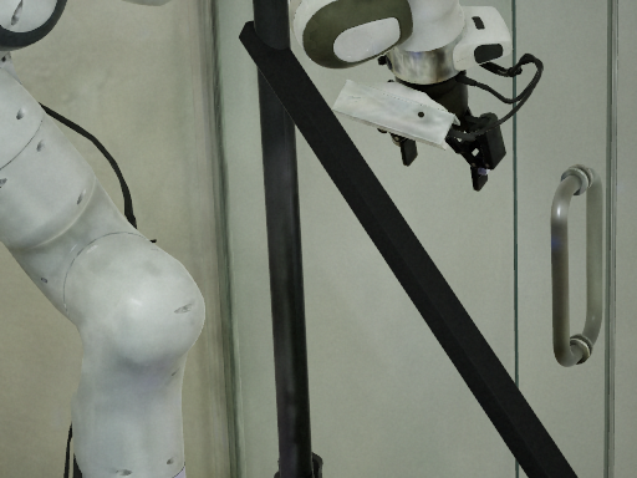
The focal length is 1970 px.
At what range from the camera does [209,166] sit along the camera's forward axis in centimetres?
300.8

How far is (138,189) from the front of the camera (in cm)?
292.0

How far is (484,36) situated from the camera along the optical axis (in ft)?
6.719

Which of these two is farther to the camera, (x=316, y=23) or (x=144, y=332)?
(x=316, y=23)

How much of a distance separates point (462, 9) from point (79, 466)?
0.609 m

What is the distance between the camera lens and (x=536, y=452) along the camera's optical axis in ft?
4.557

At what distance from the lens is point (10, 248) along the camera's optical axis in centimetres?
185.1

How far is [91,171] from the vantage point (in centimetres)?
185.3

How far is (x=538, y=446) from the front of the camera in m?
1.393

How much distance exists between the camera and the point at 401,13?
1962mm

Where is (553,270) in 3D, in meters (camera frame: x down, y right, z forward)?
(0.035, 0.260, 2.188)

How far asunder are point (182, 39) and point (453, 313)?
60.94 inches

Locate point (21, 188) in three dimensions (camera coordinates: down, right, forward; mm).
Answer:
(-46, -269, 1789)

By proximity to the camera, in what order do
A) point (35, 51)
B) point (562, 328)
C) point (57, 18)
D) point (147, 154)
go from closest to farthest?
point (57, 18) → point (562, 328) → point (35, 51) → point (147, 154)

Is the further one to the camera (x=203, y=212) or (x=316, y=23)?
(x=203, y=212)

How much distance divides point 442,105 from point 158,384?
445mm

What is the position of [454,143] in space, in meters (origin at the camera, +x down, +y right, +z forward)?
(-0.103, 0.147, 2.127)

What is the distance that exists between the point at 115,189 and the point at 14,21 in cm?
119.6

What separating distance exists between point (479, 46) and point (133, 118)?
951 mm

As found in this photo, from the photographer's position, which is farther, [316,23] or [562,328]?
[562,328]

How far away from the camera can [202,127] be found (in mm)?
2980

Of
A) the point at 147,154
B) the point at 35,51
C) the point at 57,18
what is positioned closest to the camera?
the point at 57,18

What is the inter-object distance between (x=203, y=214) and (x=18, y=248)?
1.183m
